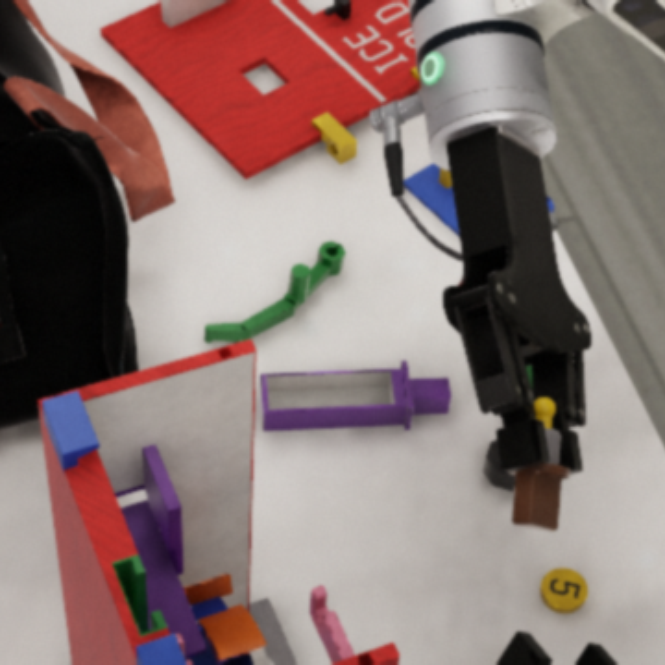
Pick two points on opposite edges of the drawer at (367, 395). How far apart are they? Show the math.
True size ≈ 10.0 cm
Opposite edges: (260, 397), (450, 394)
Size in the image = √((450 - 260)² + (397 - 394)²) = 190 px
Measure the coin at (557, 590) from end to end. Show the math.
True size ≈ 2.4 cm
Opposite edges: (539, 590), (586, 590)
Size in the image = 586 - 539 = 47 px
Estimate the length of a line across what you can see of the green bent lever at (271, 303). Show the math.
True size ≈ 8.8 cm
Opposite edges: (218, 341), (345, 253)
Size in the image = √((345 - 218)² + (341 - 253)²) = 155 px
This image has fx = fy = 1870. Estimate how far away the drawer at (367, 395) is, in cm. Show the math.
Distance = focal length · true size / size in the image = 1870 · 10.0 / 190 = 98.4 cm
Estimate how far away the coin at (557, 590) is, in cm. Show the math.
Distance = focal length · true size / size in the image = 1870 · 2.4 / 47 = 95.5 cm
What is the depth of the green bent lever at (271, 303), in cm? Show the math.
Distance = focal length · true size / size in the image = 1870 · 8.8 / 155 = 106.2 cm
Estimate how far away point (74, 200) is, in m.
0.872
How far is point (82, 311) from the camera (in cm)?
92.2
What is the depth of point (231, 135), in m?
1.097
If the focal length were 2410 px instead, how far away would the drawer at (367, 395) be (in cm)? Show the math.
Distance = focal length · true size / size in the image = 2410 · 10.0 / 190 = 126.8 cm
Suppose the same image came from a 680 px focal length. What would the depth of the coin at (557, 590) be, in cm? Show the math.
Distance = focal length · true size / size in the image = 680 · 2.4 / 47 = 34.7 cm
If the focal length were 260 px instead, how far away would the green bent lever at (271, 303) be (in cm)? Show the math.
Distance = focal length · true size / size in the image = 260 · 8.8 / 155 = 14.8 cm
